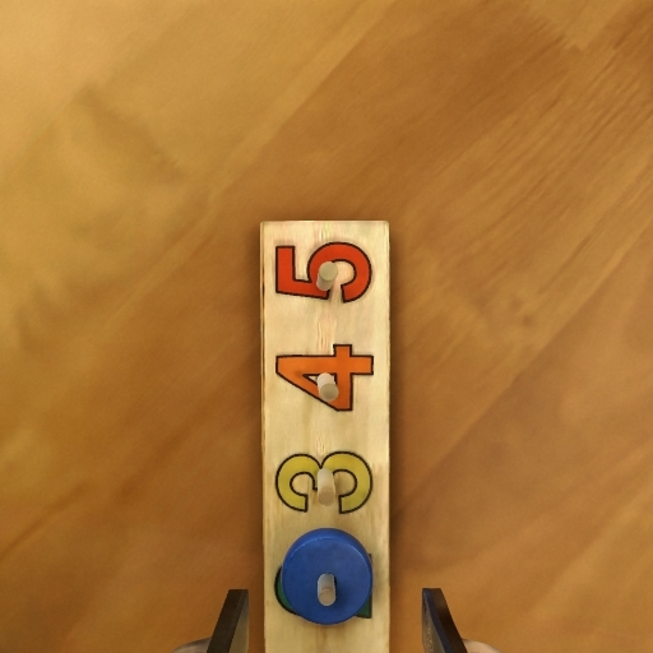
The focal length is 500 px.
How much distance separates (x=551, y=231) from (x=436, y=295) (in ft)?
0.19

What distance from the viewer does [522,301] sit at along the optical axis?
0.23 metres

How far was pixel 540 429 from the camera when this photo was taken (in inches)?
8.92

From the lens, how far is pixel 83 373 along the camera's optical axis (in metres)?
0.22

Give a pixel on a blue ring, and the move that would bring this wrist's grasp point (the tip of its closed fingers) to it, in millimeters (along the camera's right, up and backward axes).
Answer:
(341, 561), offset (3, 7, -19)

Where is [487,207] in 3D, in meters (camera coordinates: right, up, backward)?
(0.072, 0.053, -0.224)

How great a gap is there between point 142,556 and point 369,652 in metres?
0.11

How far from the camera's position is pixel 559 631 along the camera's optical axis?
229mm

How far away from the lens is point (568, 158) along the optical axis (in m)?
0.22

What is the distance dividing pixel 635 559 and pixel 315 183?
0.22 meters

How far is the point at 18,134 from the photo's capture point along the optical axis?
0.22 metres

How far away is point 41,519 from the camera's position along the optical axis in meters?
0.23

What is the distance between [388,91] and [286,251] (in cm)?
8.6

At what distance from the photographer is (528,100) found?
0.22 metres

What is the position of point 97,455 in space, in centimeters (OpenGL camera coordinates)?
(-10.3, -5.8, -22.5)
